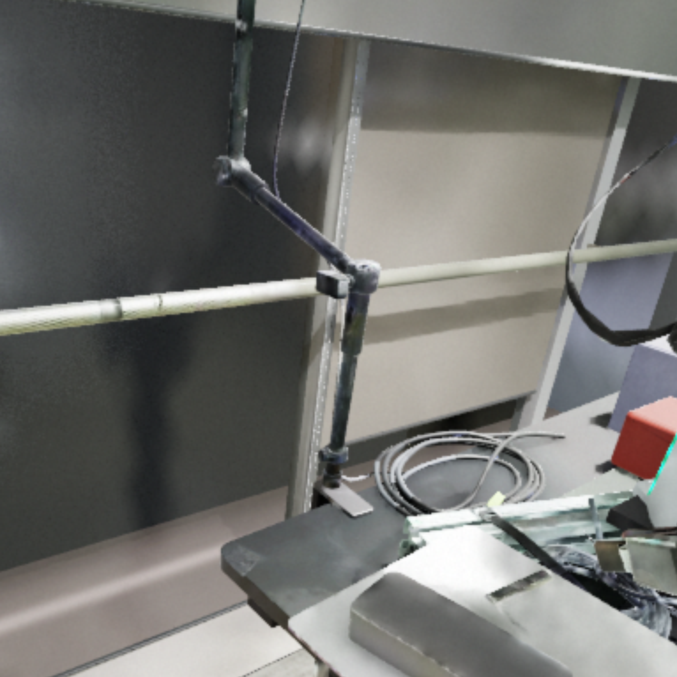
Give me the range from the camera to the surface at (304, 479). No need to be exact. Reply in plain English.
About 1.7 m.
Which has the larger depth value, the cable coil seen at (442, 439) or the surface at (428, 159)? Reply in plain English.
The surface at (428, 159), I'd say.
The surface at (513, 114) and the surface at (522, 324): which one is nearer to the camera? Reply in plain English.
the surface at (513, 114)
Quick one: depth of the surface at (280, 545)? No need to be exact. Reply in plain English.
Somewhere near 0.6 m.
